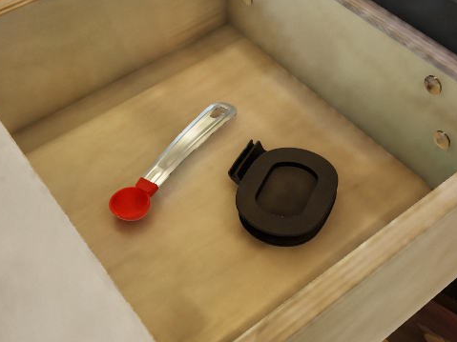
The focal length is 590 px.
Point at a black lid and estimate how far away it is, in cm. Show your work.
Pixel: (290, 202)
Edge pixels: (237, 188), (333, 205)
Apparent size = √((333 - 237)² + (205 - 188)²) = 97 px
True size ≈ 5.6 cm
Distance from the camera = focal length × true size / apparent size = 590 × 5.6 / 97 = 34.1 cm
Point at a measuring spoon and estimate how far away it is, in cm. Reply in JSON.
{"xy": [122, 204], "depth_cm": 35.1}
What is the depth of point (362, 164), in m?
0.370
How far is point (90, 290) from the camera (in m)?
0.152
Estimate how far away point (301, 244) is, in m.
0.331
